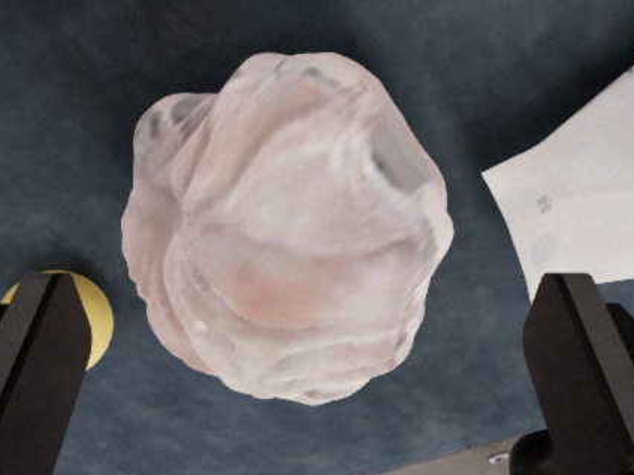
camera range to pixel <193, 460>: 42 centimetres.
the white ruffled ball seen at <298, 166> depth estimate: 17 centimetres.
real distance pixel <151, 217> to the white ruffled ball seen at <298, 166>: 5 centimetres.
pixel <422, 60> distance from lens: 23 centimetres.
nearer to lens (pixel <510, 472> / pixel <583, 85>): Pixel <583, 85>.
nearest pick (pixel <404, 435>, pixel <151, 217>): Pixel <151, 217>.
pixel <75, 457> depth: 42 centimetres.
